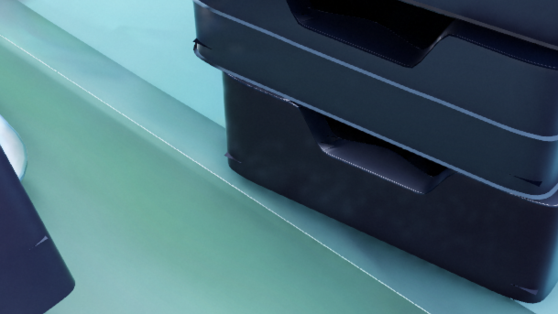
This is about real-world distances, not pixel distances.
Between pixel (x=224, y=222) and pixel (x=329, y=207), what's the distance? Tell me briefly. Answer: Just about 2.4 inches.
Which is nearer in depth, pixel (x=532, y=6) or pixel (x=224, y=222)? Answer in a sentence. Answer: Pixel (x=532, y=6) is the nearer one.
How much distance separates the camera from pixel (x=486, y=284)? Answer in a sentence. Answer: The camera is 19.4 inches from pixel (x=486, y=284).
Is pixel (x=98, y=275) at less than 46 inches from the camera? Answer: yes
